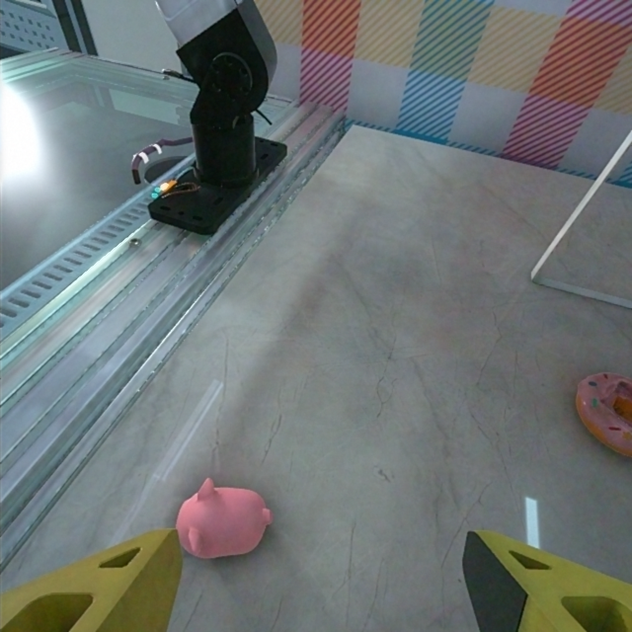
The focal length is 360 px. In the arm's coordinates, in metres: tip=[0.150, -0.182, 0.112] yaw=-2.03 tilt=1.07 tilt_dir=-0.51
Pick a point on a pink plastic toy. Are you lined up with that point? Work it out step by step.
Pink plastic toy: pixel (239, 532)
Spot straight below the gripper: (299, 593)
Offset right in the picture ≈ -0.031 m
Offset up in the picture ≈ 0.022 m
Picture right, in the arm's axes = (cos(yaw), sin(yaw)) = (cos(-2.03), sin(-2.03)) = (-0.443, -0.896)
Picture up, in the arm's axes = (-sin(yaw), cos(yaw)) = (0.896, -0.443)
Move = offset right · picture right + offset up · picture up = -0.031 · (-0.443, -0.896) + 0.022 · (0.896, -0.443) = (0.033, 0.018) m
Goal = tip + move = (0.150, -0.182) + (0.033, 0.018) = (0.183, -0.164) m
Length of the move = √(0.033² + 0.018²) = 0.038 m
Lined up (within 0.02 m)? 0.038 ≥ 0.02, so no
